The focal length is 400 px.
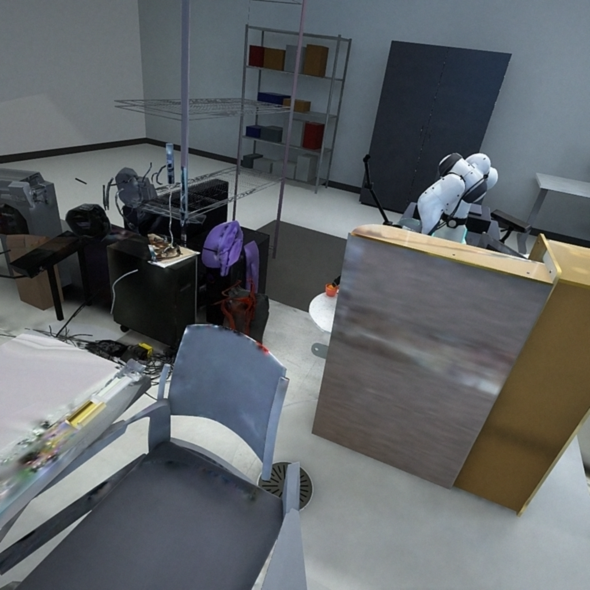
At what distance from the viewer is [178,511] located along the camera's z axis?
0.909 metres

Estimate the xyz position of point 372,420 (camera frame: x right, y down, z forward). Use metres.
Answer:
(0.324, 0.524, 1.671)

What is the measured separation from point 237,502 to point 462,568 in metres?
0.982

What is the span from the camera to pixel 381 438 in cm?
169.5

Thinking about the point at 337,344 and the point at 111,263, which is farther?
the point at 111,263

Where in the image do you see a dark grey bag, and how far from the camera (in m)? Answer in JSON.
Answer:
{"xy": [248, 316], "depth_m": 2.210}

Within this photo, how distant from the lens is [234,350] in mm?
1027

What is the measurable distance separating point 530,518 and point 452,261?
1150 millimetres

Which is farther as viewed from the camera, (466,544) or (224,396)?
(466,544)

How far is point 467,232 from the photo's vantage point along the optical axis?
243.2 centimetres

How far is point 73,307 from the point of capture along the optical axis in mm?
2466

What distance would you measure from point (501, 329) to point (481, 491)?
30.16 inches

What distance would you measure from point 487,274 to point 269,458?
85.1 cm

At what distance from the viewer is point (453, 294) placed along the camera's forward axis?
131.3 centimetres

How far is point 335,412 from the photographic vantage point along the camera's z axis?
173.1 centimetres

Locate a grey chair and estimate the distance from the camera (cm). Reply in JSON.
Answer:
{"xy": [165, 533], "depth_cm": 86.3}

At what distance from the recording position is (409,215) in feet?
8.494

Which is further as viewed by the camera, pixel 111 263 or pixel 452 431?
pixel 111 263

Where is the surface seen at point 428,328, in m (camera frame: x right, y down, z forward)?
(0.466, 0.116, 1.397)
